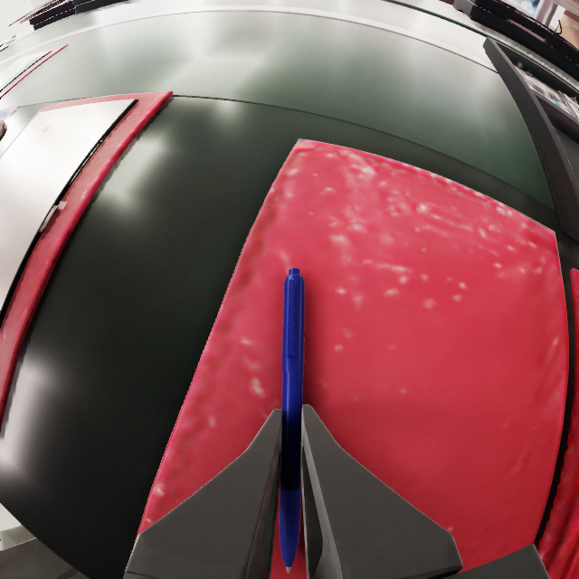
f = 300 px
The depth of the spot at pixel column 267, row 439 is 0.077 m.
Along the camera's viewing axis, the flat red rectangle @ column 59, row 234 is 0.149 m out.
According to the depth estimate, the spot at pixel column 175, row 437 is 0.105 m from the camera.
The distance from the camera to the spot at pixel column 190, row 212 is 0.159 m.
